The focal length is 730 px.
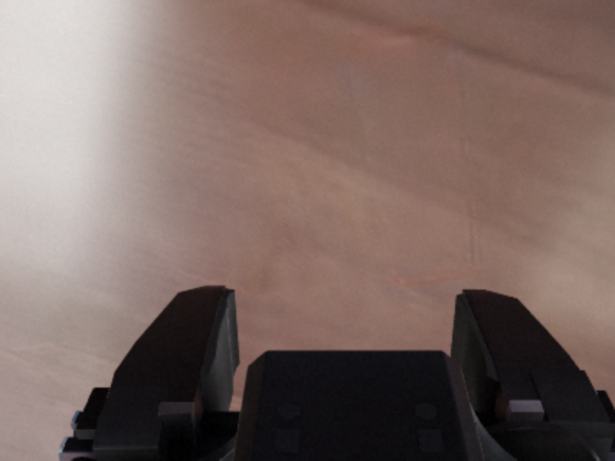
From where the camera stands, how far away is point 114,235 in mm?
300

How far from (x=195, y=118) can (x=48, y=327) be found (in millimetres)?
122

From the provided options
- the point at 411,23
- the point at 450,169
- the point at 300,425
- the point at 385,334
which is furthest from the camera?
the point at 385,334

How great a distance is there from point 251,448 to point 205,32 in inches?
8.01

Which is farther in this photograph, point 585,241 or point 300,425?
point 585,241

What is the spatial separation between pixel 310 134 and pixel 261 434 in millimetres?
202

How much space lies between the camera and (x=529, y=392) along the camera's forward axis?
0.12 metres

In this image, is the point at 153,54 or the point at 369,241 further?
the point at 369,241

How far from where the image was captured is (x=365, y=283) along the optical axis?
306 mm

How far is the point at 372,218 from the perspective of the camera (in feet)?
0.95

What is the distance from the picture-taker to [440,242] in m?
0.29

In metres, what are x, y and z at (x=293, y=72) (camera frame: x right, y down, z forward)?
(-0.005, -0.057, 0.264)

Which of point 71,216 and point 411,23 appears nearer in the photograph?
point 411,23

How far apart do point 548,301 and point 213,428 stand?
0.21 meters

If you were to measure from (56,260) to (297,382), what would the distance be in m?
0.24

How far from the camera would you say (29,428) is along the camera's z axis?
0.35m

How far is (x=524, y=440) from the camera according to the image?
0.11 m

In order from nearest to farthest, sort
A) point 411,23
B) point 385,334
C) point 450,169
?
point 411,23 < point 450,169 < point 385,334

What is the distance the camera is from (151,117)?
0.900ft

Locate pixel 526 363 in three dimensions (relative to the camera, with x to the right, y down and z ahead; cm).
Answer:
(4.0, 2.4, 13.1)

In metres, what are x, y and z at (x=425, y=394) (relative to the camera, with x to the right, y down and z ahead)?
(0.014, 0.020, 0.087)

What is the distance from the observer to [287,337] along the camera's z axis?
1.054 feet

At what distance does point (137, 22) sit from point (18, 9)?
0.136 feet
